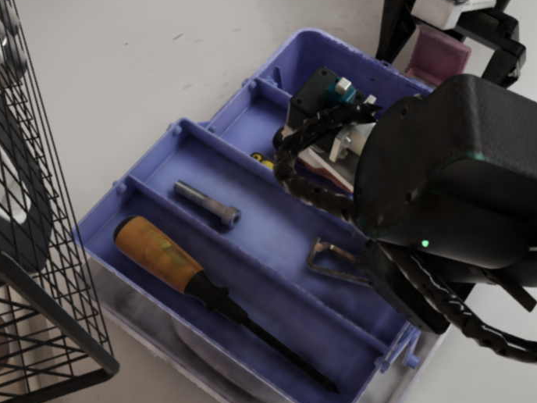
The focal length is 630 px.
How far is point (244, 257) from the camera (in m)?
0.44
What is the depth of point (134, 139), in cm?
62.5
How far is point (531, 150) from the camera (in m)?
0.22
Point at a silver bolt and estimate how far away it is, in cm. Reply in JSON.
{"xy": [219, 209], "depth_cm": 45.2}
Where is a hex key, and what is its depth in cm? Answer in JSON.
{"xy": [349, 276], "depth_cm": 43.4}
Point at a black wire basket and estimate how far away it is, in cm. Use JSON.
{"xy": [18, 276], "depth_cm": 13.4}
